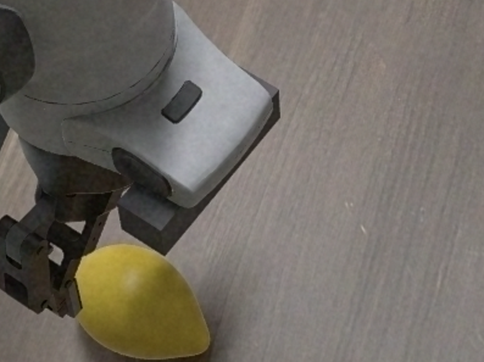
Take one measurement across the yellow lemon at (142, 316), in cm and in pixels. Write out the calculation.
Actual span: about 6.3 cm
Edge pixels: (138, 246), (145, 359)
Apparent span = sqrt((145 - 138)^2 + (359 - 246)^2) = 113 px
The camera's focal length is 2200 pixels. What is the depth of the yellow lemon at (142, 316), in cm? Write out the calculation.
Distance from the camera = focal length * actual span / apparent span = 2200 * 6.3 / 113 = 122.7 cm
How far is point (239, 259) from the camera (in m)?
1.275
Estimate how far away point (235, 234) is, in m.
1.283
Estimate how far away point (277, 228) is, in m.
1.282
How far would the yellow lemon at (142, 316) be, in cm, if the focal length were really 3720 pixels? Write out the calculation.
Distance from the camera = focal length * actual span / apparent span = 3720 * 6.3 / 113 = 207.4 cm
